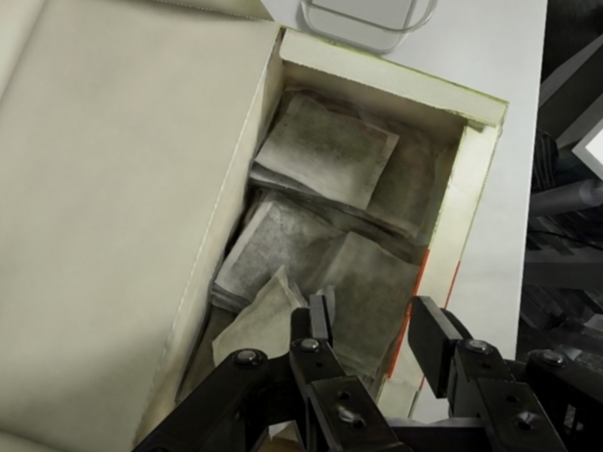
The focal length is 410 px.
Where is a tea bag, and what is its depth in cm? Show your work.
Position in the image: (341, 152)
Edges: (275, 126), (380, 174)
Size in pixels = √((380 − 275)² + (174 − 126)²) = 115 px
True size ≈ 7.6 cm
Depth = focal length × true size / size in pixels = 410 × 7.6 / 115 = 27.1 cm
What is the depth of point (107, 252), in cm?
21.3
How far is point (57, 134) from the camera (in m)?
0.218
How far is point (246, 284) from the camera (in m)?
0.264
